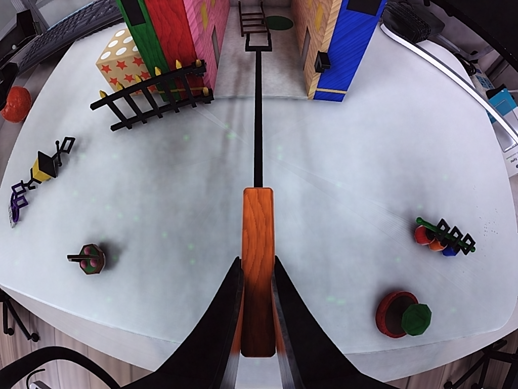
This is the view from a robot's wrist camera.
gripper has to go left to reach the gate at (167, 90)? Yes.
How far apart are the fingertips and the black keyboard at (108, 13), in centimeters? approx 43.6 cm
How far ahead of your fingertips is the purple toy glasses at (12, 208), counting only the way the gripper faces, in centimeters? Close to 5.6 cm.
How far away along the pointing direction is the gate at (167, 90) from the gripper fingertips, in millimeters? The gate at (167, 90) is 117 mm ahead.
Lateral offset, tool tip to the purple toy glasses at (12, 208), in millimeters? It's 295 mm to the left.
